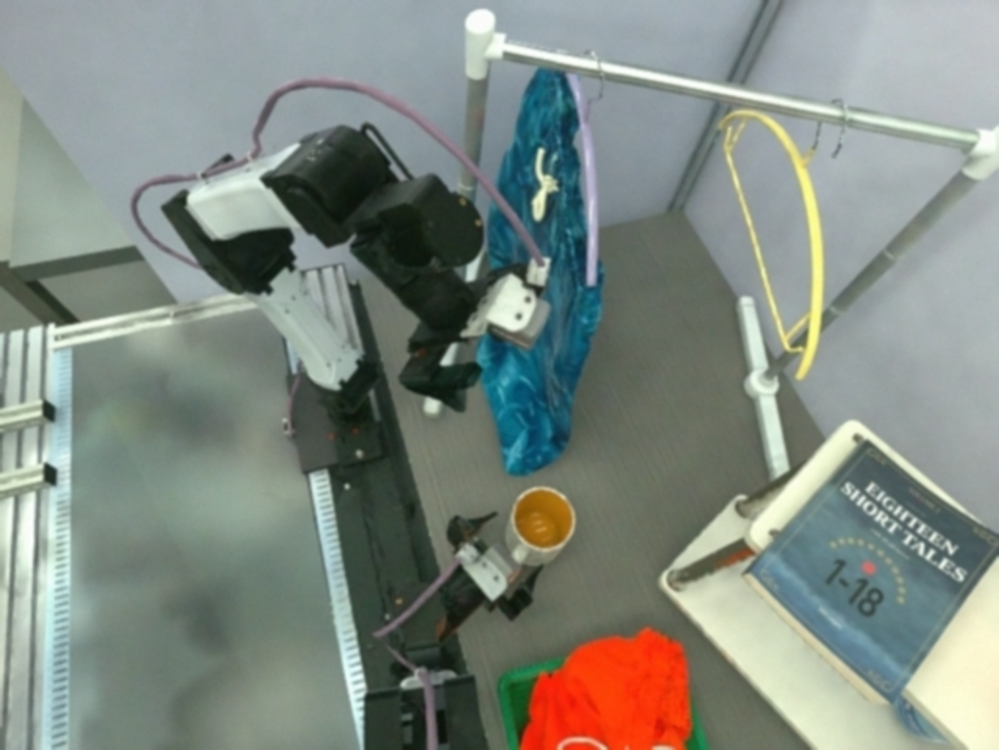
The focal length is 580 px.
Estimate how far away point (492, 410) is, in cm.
100.1
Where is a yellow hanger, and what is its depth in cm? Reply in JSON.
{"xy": [815, 252], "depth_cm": 61.5}
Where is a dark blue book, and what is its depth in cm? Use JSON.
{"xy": [901, 582], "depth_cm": 54.1}
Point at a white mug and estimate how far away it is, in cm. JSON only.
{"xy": [542, 536], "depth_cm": 90.4}
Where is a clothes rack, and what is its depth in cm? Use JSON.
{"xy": [974, 142], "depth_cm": 57.7}
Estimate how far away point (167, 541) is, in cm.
86.7
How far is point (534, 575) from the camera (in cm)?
78.4
